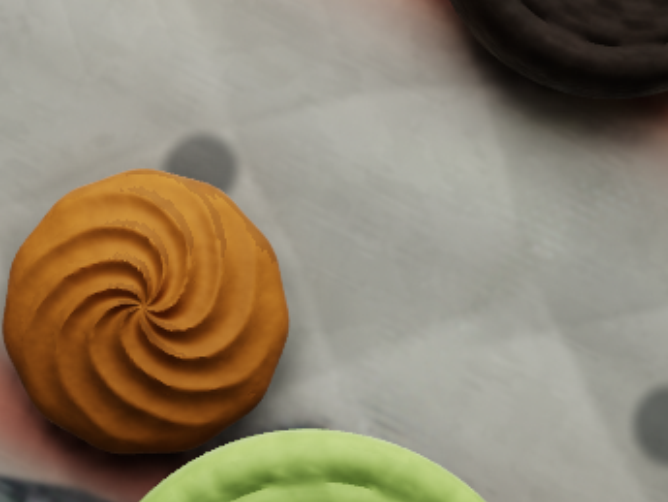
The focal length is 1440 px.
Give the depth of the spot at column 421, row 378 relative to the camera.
It's roughly 17.2 centimeters from the lens.

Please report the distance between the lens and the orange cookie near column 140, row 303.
Roughly 15.8 centimeters from the viewpoint.

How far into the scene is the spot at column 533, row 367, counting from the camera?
Estimated at 17.4 centimeters.

